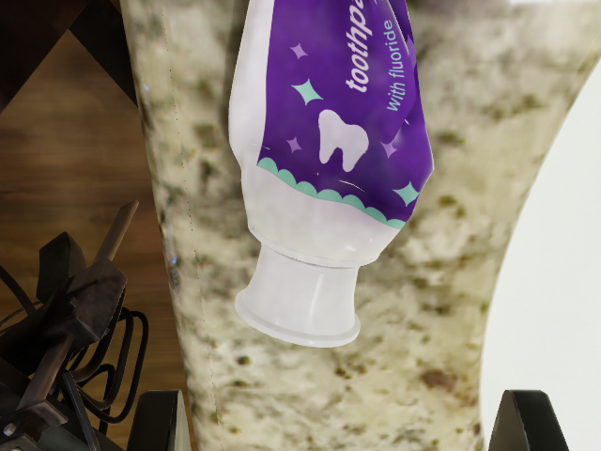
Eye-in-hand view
viewer distance to the cord at column 91, row 443 (millimetres):
416
viewer distance to the spot at pixel column 333, row 51 (millimetres):
125
viewer distance to the purple toothpaste tube at column 362, row 141 (millimetres):
138
viewer distance to the spot at pixel column 525, row 18 (millimetres):
145
viewer distance to the spot at pixel column 375, row 307 (millimetres):
196
viewer distance to the spot at pixel column 363, row 19 (millimetres):
113
the spot at pixel column 463, row 350 depth value (millimetres):
207
